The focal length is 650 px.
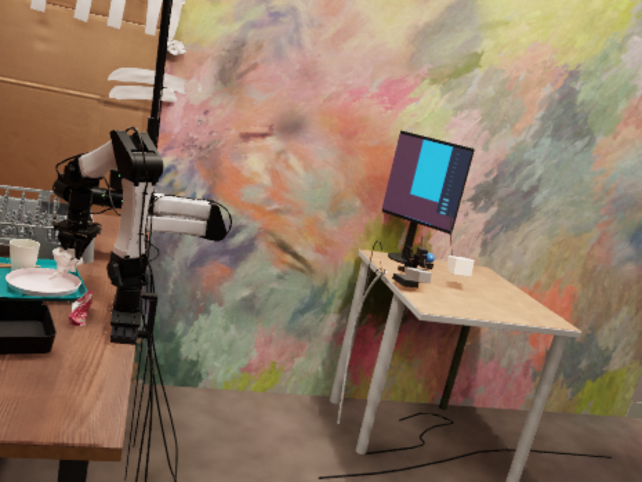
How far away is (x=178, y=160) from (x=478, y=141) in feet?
4.32

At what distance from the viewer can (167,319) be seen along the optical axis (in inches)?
110.77

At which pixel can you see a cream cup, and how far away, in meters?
(21, 256), 1.788 meters

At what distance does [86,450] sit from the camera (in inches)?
44.20

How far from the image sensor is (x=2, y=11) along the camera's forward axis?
2349mm

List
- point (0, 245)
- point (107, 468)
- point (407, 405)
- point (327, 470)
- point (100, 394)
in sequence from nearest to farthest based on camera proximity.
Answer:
point (100, 394), point (0, 245), point (107, 468), point (327, 470), point (407, 405)

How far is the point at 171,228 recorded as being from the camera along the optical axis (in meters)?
2.12

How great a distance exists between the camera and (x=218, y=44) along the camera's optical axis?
2553mm

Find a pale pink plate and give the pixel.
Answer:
(58, 287)

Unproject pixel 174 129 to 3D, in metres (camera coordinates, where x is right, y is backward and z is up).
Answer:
(-0.581, -2.602, 0.443)

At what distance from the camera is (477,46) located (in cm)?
279.0

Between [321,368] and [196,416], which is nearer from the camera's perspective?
[196,416]

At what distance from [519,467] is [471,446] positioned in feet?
1.26

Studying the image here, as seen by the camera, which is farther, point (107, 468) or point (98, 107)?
point (98, 107)

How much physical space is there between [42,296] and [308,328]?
1487 millimetres

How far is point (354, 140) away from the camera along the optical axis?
278.1 cm

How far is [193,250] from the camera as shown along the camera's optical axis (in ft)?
9.04

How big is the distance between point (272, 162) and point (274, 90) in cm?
29.0

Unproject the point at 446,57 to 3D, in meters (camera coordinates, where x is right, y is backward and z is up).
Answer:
(0.534, -2.773, 0.777)
